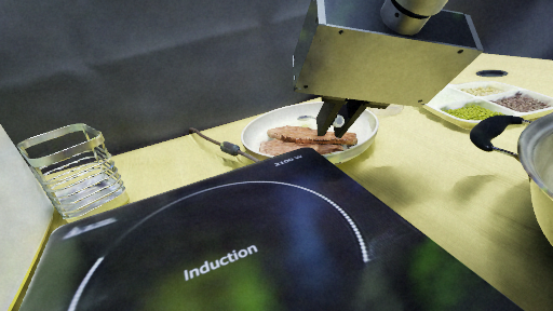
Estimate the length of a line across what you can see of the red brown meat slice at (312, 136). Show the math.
Real span ≈ 14.5 cm
Endpoints: (266, 132), (357, 140)
Span in the image = √((357 − 266)² + (140 − 132)²) = 91 px
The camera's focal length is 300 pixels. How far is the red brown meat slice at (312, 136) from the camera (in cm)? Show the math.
Depth = focal length × real span / span in the image = 300 × 14.5 / 91 = 47.8 cm
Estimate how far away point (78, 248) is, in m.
0.263
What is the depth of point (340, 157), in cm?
39.0
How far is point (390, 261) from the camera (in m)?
0.204
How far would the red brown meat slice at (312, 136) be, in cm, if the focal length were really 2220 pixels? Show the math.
Depth = focal length × real span / span in the image = 2220 × 14.5 / 91 = 353.7 cm
